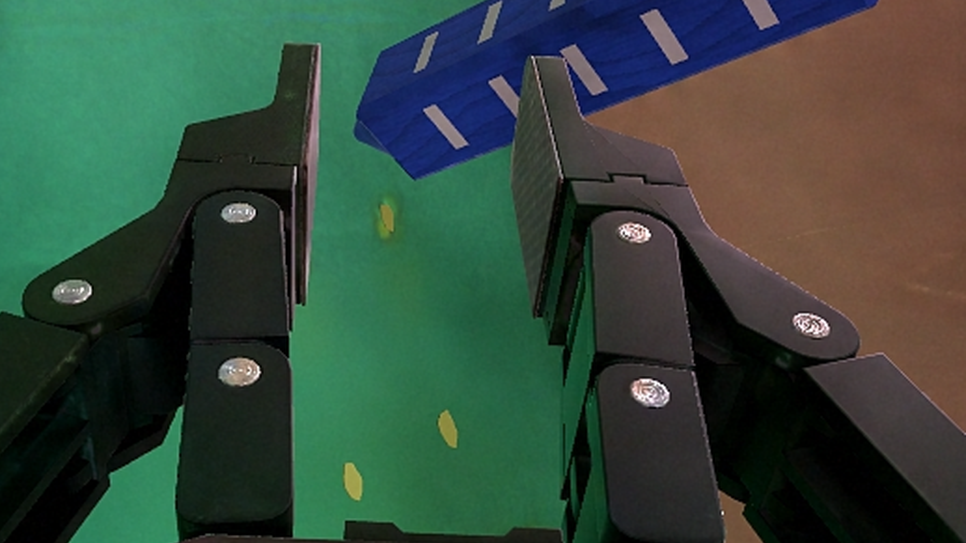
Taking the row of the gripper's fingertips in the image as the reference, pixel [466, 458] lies below it.
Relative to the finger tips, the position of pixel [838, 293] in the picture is lower.
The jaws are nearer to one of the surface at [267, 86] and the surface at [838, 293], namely the surface at [267, 86].
